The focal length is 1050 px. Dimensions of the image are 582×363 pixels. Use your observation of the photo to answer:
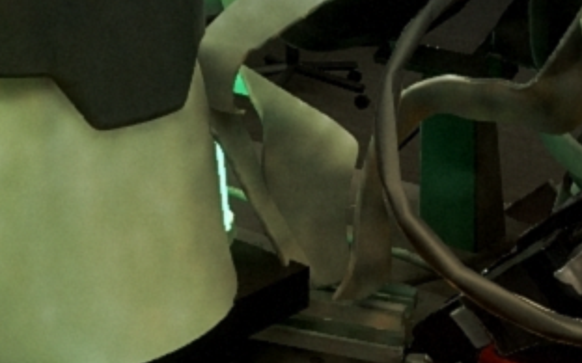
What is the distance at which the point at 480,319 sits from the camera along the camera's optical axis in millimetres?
376

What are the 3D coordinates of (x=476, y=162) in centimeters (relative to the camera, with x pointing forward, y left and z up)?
(53.7, -9.4, 0.9)

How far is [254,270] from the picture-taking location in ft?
1.446

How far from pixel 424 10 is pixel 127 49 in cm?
13.4

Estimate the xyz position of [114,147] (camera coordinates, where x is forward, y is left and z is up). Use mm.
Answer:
(353, 59, 11)

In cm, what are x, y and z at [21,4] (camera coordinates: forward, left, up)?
(32.5, 8.3, 5.5)

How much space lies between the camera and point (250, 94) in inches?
18.39

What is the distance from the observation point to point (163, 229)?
14.67 inches

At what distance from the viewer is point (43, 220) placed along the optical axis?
350 millimetres

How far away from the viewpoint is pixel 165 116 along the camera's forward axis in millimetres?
366

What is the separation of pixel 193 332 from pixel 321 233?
0.105 m

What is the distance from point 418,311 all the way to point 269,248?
0.334 ft

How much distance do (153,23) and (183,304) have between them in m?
0.103

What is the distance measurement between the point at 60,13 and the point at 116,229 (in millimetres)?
77

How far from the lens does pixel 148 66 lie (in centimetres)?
35.1

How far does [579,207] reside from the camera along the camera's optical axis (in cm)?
36.9

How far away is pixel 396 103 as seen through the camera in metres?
0.222
